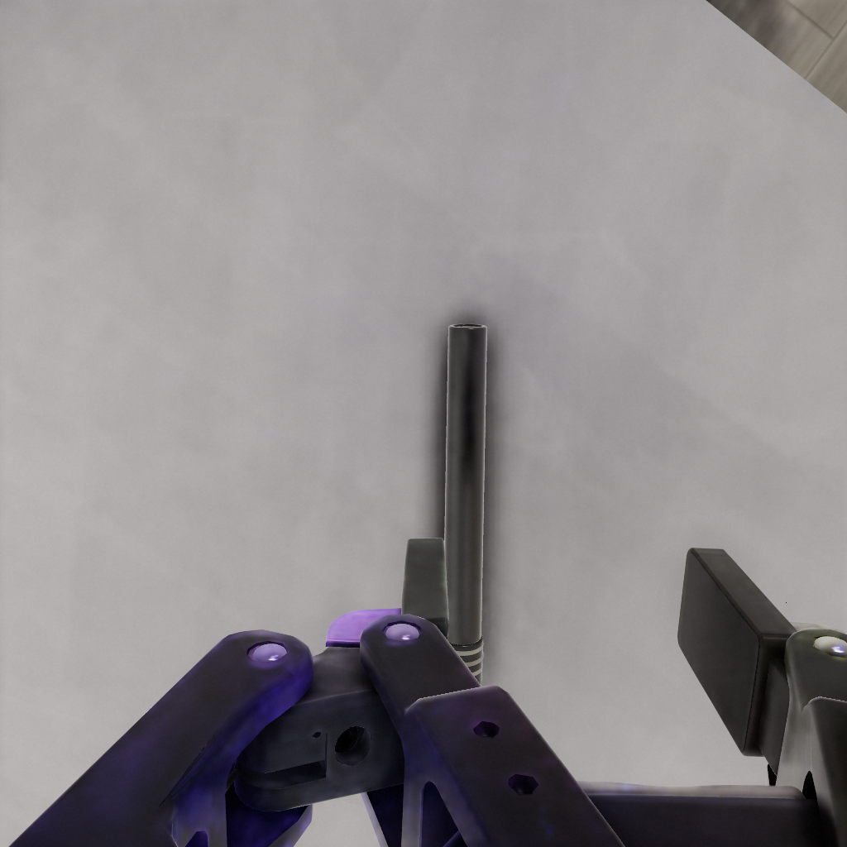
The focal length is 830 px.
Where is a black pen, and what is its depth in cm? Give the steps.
Position in the image: (459, 578)
Opposite edges: (461, 645), (467, 324)
Size in pixels = √((467 - 461)² + (645 - 324)²) = 321 px
True size ≈ 8.3 cm
Distance = focal length × true size / size in pixels = 830 × 8.3 / 321 = 21.5 cm
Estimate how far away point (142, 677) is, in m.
0.228
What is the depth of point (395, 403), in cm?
21.1
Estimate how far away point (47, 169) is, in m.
0.196
